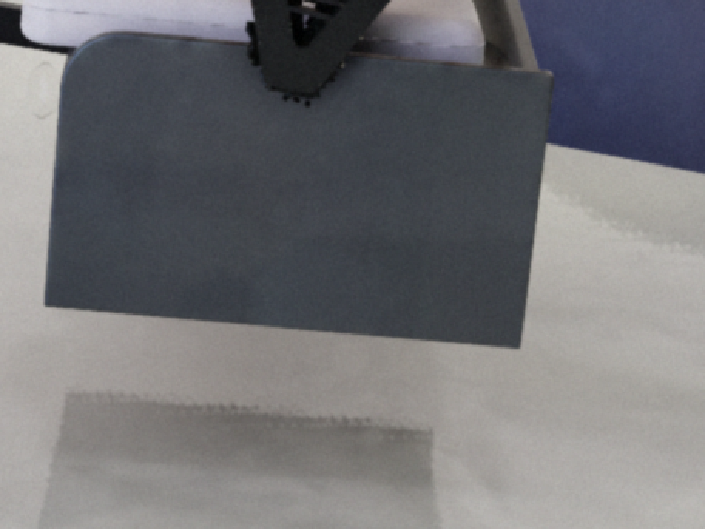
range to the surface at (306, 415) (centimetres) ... 97.6
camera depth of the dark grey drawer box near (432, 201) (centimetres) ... 87.7
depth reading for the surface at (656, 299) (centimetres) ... 114.0
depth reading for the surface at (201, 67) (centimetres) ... 86.3
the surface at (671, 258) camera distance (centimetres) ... 119.6
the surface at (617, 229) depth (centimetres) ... 122.8
